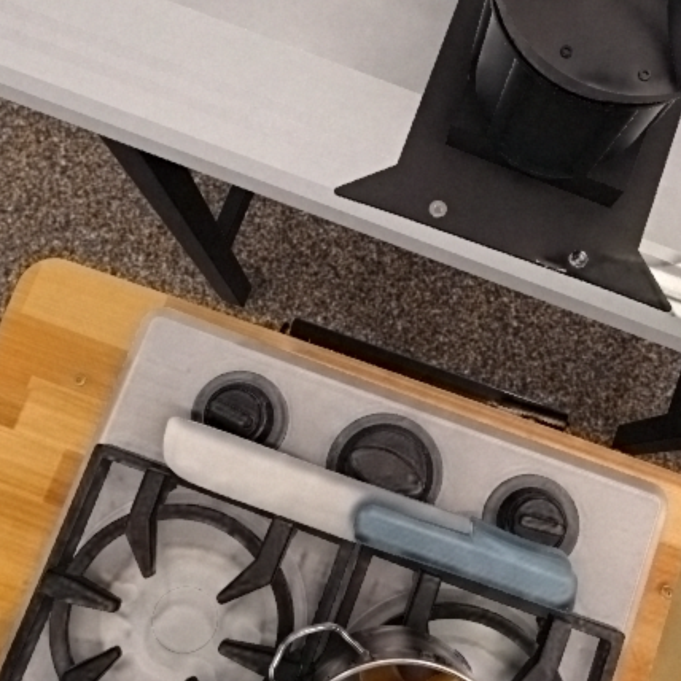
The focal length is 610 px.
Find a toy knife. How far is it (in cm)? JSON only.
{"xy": [193, 451], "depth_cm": 28.2}
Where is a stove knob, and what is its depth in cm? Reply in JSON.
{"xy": [374, 446], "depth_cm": 28.7}
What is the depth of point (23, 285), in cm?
32.5
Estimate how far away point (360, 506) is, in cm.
28.3
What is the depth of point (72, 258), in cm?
87.0
